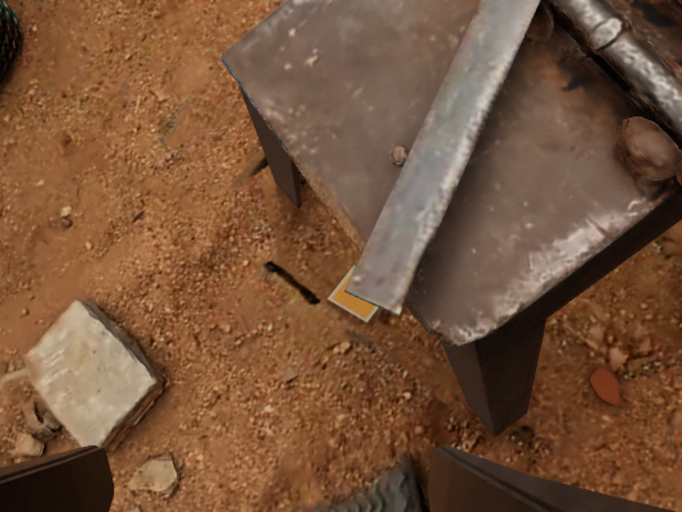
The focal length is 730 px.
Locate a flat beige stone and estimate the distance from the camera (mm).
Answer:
(156, 475), 687 mm

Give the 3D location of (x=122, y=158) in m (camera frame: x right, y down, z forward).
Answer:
(-0.230, -0.103, 0.756)

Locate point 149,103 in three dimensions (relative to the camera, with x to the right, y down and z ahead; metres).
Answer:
(-0.203, -0.162, 0.762)

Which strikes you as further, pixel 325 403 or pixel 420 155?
pixel 325 403

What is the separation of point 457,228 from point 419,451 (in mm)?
460

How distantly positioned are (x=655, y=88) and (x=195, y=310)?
0.547m

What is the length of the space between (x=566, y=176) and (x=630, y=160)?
0.072 ft

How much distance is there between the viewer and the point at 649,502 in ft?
2.151

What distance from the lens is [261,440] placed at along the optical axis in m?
0.693

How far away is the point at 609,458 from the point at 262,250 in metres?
0.379

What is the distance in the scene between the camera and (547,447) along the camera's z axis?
678 mm

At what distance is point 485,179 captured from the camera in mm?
271

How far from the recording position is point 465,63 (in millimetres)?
246

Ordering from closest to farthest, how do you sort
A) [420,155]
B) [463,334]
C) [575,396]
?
[420,155]
[463,334]
[575,396]

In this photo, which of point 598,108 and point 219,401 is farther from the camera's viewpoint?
point 219,401

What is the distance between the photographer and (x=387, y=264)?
0.752 feet

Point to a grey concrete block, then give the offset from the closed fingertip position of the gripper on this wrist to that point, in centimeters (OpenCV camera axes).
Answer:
(108, 370), offset (-20.8, 7.1, 55.2)

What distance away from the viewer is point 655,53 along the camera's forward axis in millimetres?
249

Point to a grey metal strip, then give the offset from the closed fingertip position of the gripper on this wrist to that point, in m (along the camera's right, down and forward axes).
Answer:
[435, 146], offset (0.044, -0.073, 0.111)

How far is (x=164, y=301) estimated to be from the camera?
72.5 cm
